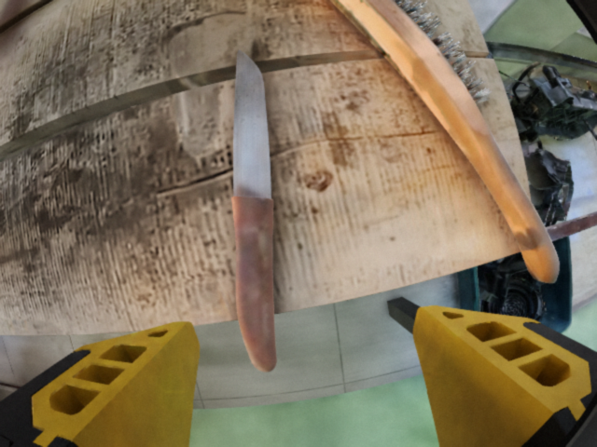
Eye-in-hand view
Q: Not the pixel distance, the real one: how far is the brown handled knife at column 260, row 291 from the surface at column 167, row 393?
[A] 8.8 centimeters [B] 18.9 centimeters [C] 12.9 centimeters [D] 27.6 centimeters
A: A
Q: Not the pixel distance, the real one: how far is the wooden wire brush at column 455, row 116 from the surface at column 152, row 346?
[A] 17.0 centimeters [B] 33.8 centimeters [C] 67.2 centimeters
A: A
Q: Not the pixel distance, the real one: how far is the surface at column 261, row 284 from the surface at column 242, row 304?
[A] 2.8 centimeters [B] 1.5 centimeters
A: B
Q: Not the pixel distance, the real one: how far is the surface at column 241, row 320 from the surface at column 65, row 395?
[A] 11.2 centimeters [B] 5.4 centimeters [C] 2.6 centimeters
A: A
